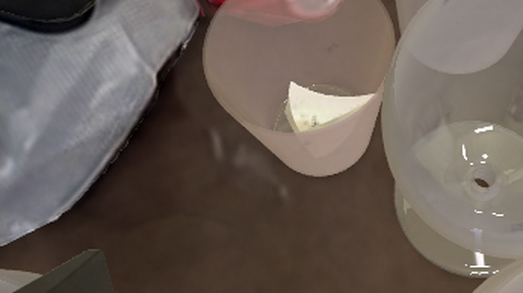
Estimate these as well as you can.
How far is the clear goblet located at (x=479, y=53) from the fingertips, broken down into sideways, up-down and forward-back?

5.0 cm to the right; 0.9 cm up; 9.9 cm forward

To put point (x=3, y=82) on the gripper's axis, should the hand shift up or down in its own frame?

down

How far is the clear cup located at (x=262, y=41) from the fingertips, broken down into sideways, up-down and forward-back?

2.7 cm to the left; 0.3 cm up; 12.7 cm forward

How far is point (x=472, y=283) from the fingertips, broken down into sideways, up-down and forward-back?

5.6 cm to the right; 8.3 cm down; 8.6 cm forward

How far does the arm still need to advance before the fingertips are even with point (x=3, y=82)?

12.0 cm

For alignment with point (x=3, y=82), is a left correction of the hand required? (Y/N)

Y

